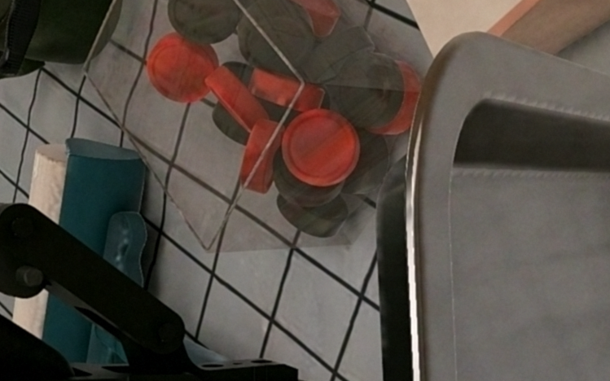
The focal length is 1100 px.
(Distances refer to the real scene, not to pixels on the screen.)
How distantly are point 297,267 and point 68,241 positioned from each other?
220mm

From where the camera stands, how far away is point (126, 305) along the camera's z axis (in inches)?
11.43

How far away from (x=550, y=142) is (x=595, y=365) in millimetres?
72

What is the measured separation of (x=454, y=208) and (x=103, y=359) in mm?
415

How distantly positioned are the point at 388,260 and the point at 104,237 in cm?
42.5

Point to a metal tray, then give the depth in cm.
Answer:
(524,300), 20.6 cm

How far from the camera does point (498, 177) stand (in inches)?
7.76

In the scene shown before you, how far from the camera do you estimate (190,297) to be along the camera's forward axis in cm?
55.4

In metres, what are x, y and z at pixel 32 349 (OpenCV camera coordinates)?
(-0.068, 0.040, 0.279)

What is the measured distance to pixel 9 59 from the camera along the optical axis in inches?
20.98

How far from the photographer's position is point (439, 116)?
0.447ft

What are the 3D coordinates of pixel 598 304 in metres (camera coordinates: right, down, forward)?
(0.068, 0.026, 0.253)

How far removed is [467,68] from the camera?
5.72 inches

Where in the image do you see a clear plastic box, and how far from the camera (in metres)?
[251,88], 0.396 metres

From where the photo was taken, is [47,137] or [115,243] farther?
[47,137]

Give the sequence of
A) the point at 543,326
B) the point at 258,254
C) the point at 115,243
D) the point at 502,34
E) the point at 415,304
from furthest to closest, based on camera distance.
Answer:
the point at 115,243 > the point at 258,254 > the point at 502,34 > the point at 543,326 > the point at 415,304

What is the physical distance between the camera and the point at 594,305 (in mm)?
250

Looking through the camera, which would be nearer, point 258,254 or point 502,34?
point 502,34

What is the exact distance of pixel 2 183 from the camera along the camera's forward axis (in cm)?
69.0
